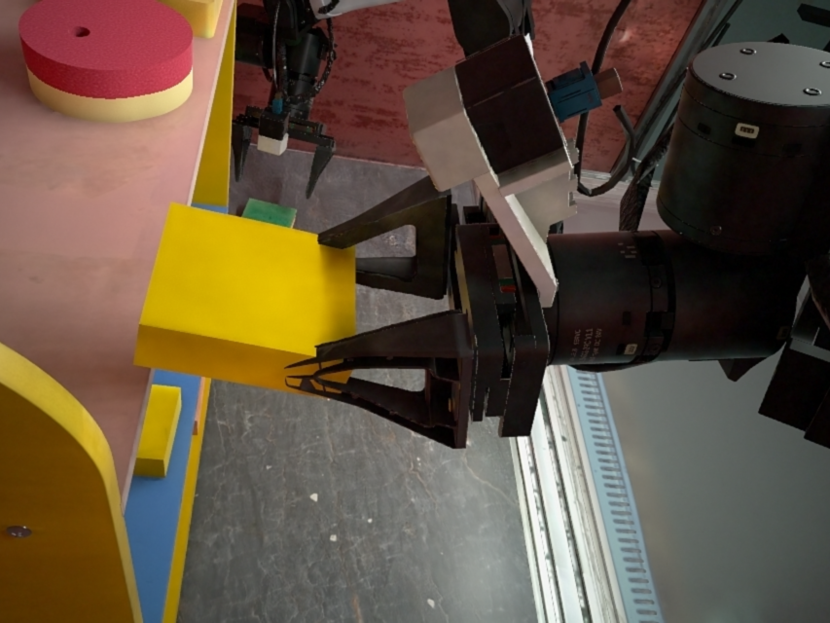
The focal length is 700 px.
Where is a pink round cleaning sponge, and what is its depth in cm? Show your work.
Location: (122, 45)
Opposite edges: (25, 61), (192, 61)
Span in the image = 192 - 25 = 167 px
Physical span: about 9.9 cm
Distance from the camera = focal length * physical span / span in the image = 700 * 9.9 / 167 = 41.5 cm
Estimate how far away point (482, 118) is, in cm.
22.1
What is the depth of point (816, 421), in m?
0.26
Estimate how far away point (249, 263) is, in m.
0.30
